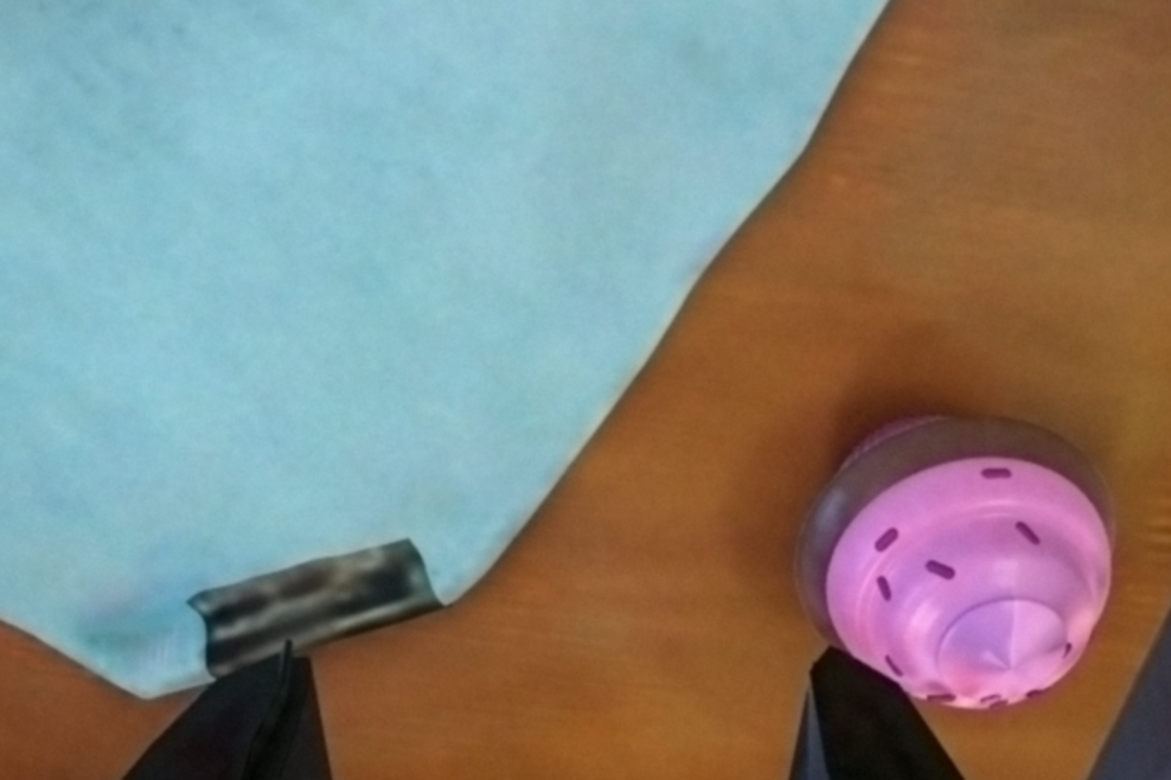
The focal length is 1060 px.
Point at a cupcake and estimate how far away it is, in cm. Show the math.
Position in the image: (974, 564)
Edge pixels: (802, 526), (1108, 587)
Span in the image = √((1108 − 802)² + (587 − 526)²) = 312 px
Physical span ≈ 4.8 cm
Depth = focal length × physical span / span in the image = 1060 × 4.8 / 312 = 16.3 cm
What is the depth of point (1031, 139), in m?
0.172
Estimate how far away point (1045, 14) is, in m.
0.163
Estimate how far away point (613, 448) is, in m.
0.198
